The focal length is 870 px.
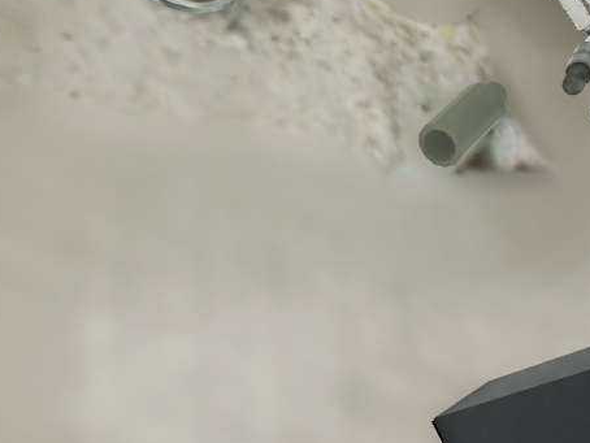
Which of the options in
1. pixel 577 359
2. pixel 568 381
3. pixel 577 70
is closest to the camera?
pixel 568 381

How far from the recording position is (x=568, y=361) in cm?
35.8

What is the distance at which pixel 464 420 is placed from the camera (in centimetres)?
37.9

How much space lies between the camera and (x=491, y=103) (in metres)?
0.467

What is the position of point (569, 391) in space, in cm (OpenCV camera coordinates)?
(10.6, 6.5, 33.0)

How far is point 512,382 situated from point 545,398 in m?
0.039

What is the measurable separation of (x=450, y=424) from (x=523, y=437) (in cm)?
4.0

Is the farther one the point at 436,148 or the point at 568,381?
the point at 436,148

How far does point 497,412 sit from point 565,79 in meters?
0.255

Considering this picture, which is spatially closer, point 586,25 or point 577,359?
point 577,359

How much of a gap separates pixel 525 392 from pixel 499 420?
2.3 cm

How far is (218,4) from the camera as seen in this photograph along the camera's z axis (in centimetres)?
42.5

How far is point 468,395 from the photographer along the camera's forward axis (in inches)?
16.03

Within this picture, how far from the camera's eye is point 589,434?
329 millimetres

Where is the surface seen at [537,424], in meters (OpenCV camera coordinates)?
(0.098, 0.082, 0.347)

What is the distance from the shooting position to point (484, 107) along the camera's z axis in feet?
1.517

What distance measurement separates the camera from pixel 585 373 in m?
0.321
